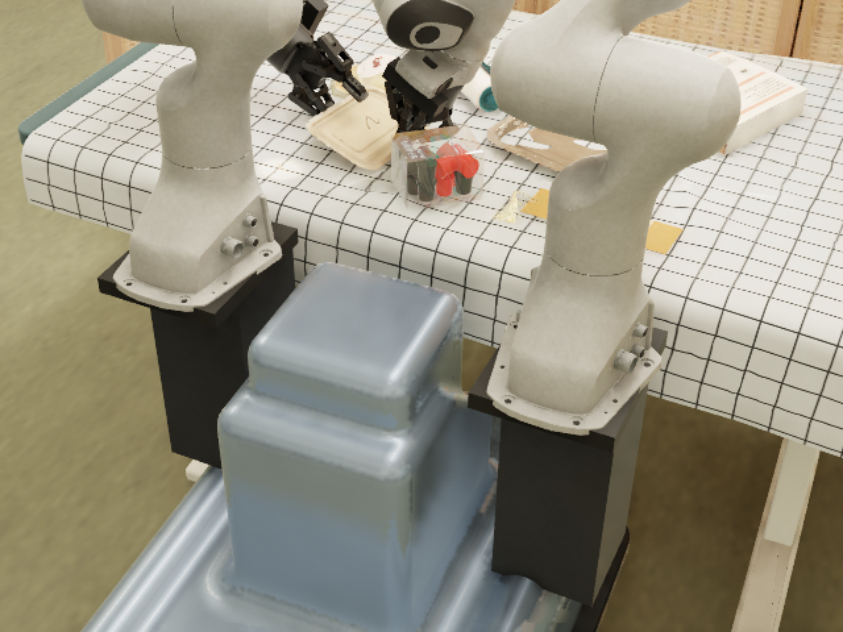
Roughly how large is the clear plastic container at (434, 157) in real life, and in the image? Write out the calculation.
Physical span ≈ 10.8 cm
Edge pixels: (433, 129), (442, 205)
Apparent span = √((442 − 433)² + (205 − 129)²) = 77 px
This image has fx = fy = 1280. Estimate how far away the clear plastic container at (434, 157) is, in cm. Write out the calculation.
Distance from the camera = focal length × physical span / apparent span = 1280 × 10.8 / 77 = 179.5 cm
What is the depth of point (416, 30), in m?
1.589
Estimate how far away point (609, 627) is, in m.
2.096
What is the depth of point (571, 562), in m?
1.613
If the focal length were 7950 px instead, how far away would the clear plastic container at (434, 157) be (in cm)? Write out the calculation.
Distance from the camera = focal length × physical span / apparent span = 7950 × 10.8 / 77 = 1115.1 cm
